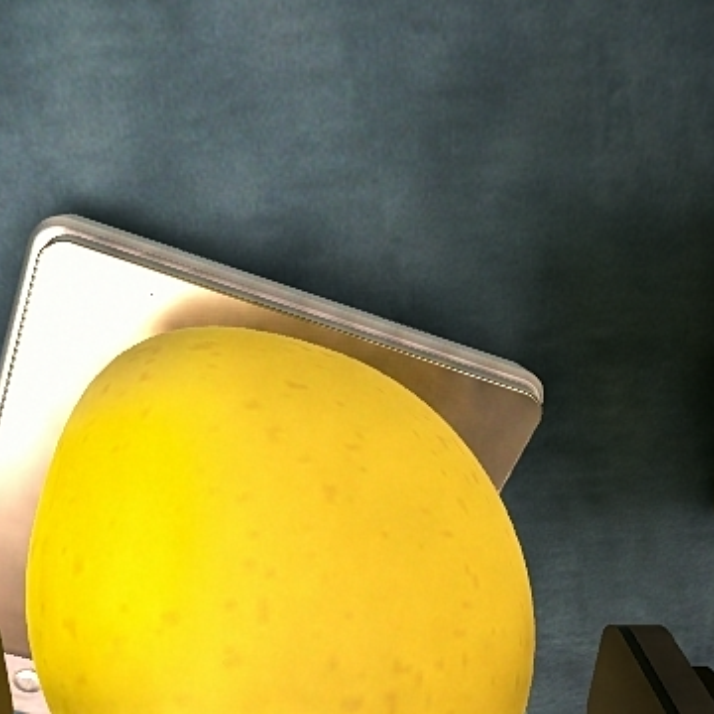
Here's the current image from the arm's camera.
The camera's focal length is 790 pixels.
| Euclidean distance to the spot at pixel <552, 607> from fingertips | 10.2 cm. |
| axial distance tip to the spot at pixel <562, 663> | 6.2 cm. |
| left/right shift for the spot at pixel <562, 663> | Right 7.1 cm. |
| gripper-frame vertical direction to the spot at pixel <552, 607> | Down. |
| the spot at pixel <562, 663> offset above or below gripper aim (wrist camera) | Down 6.6 cm. |
